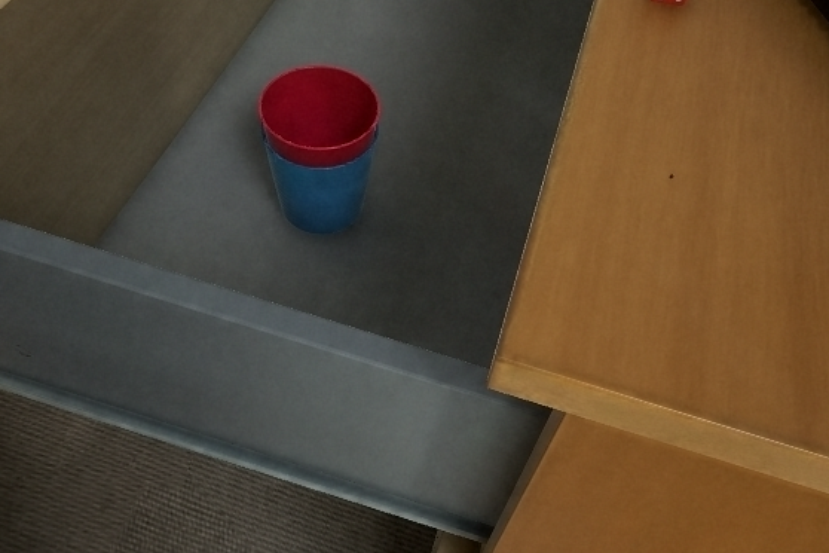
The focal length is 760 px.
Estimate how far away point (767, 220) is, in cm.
26.7
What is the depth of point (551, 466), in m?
0.269
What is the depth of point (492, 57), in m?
0.663
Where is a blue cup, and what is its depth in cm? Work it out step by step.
Pixel: (296, 185)
Edges: (273, 178), (368, 178)
Size in pixels = 368 - 273 = 95 px
Real size: about 6.0 cm
Distance from the camera = focal length * real size / size in pixels = 760 * 6.0 / 95 = 48.0 cm
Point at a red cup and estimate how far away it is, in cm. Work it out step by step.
Pixel: (308, 122)
Edges: (260, 116), (378, 116)
Size in pixels = 378 - 260 = 118 px
Real size: about 7.3 cm
Distance from the camera = focal length * real size / size in pixels = 760 * 7.3 / 118 = 47.0 cm
